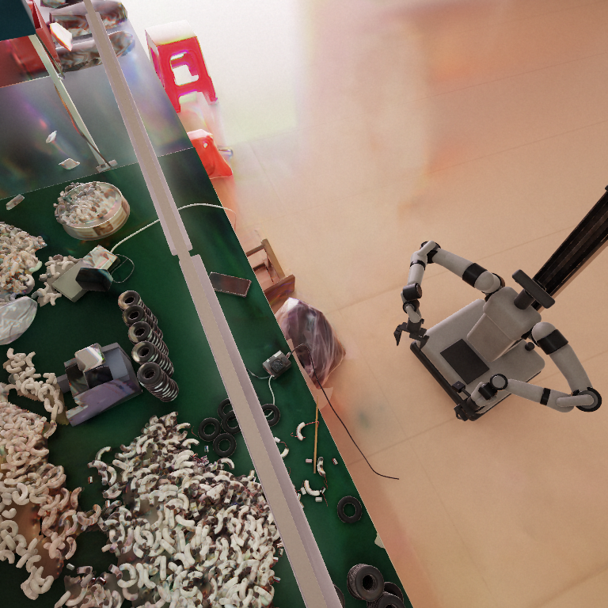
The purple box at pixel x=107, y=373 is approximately 20 centimeters in width.
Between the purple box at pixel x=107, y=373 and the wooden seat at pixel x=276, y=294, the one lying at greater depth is the wooden seat.
